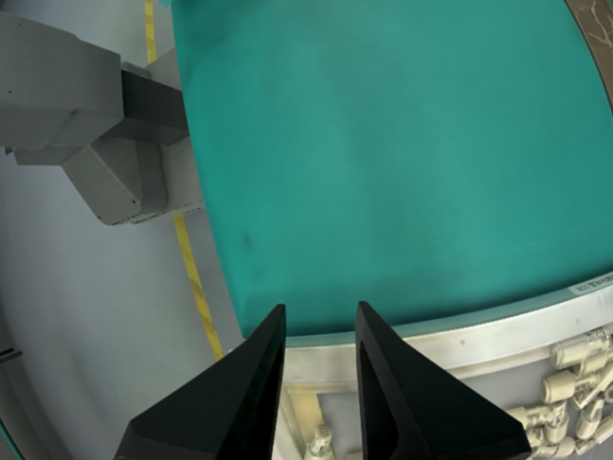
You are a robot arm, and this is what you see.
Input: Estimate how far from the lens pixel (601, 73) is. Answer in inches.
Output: Somewhere near 4.6 in.
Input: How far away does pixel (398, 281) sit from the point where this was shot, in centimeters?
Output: 18.0 cm.
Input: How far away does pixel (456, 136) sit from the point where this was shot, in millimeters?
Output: About 158 mm.
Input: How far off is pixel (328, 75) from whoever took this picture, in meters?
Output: Pixel (328, 75) sits about 0.175 m away.
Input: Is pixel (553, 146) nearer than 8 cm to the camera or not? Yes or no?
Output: no
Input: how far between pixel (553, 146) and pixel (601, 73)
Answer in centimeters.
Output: About 7.6 cm apart.
